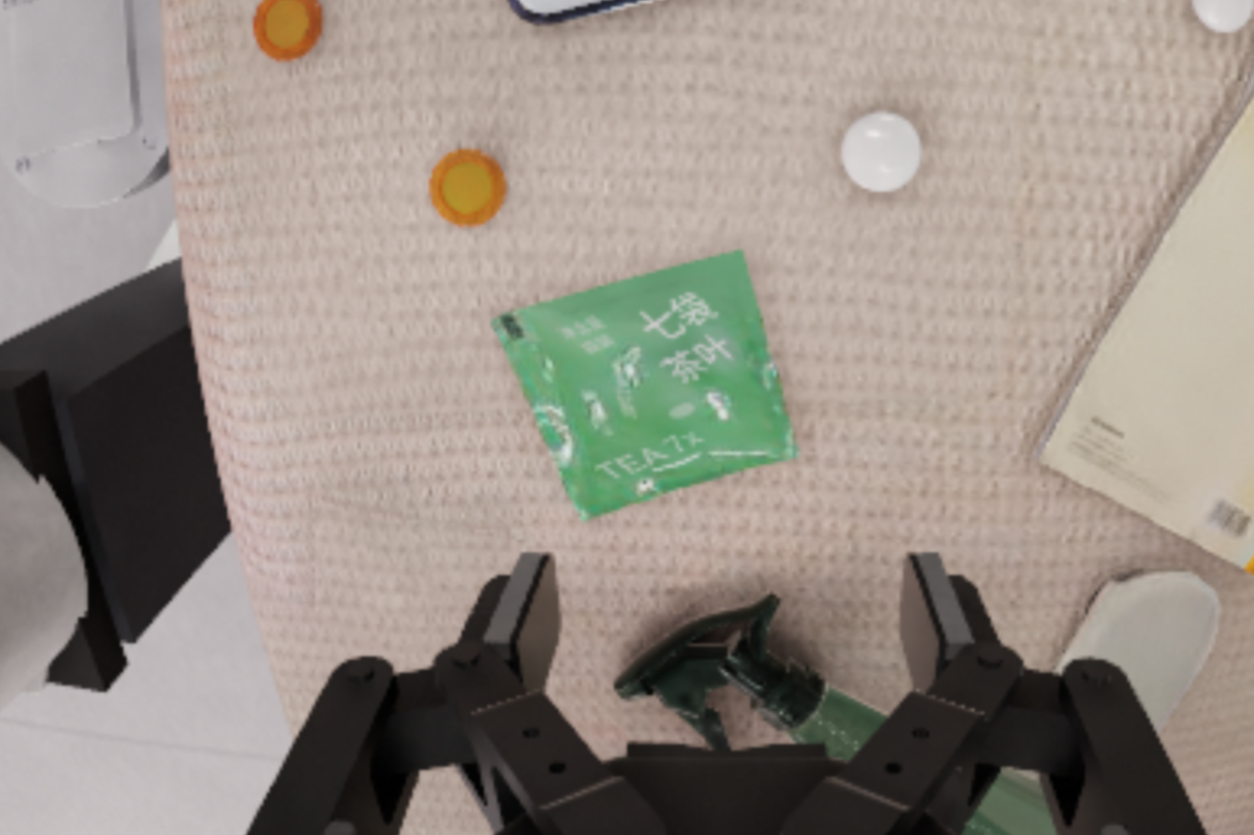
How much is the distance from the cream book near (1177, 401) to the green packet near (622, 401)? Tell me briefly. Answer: Close to 0.232 m.
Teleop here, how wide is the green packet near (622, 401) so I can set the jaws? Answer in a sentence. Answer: I'd say 0.097 m.
